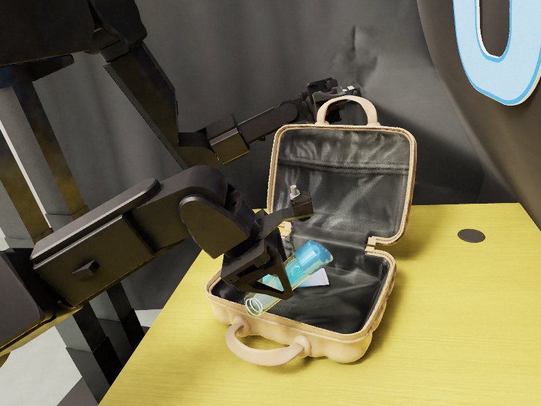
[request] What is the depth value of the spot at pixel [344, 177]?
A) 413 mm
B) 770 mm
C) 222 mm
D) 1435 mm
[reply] B
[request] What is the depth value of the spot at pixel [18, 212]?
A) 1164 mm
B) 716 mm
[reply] B
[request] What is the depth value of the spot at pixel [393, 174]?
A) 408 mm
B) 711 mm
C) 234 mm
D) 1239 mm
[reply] B
